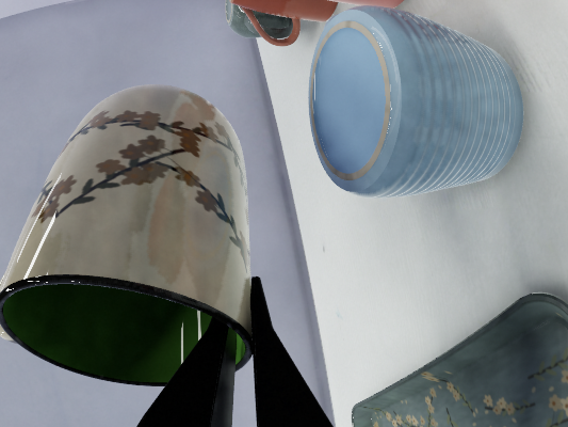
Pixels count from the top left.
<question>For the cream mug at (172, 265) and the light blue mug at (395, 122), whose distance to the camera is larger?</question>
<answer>light blue mug</answer>
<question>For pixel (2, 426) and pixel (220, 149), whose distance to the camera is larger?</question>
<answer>pixel (2, 426)</answer>
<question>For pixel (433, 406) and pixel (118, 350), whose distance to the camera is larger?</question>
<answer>pixel (433, 406)</answer>
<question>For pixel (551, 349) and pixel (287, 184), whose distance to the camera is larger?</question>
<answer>pixel (287, 184)</answer>
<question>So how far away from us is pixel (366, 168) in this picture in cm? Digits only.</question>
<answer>15.0</answer>
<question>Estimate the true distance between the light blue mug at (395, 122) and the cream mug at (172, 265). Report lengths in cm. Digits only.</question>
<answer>9.7</answer>
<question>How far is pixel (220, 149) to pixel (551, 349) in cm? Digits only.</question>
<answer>19.7</answer>
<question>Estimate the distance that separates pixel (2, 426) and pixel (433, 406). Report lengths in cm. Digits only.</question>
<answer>58.0</answer>
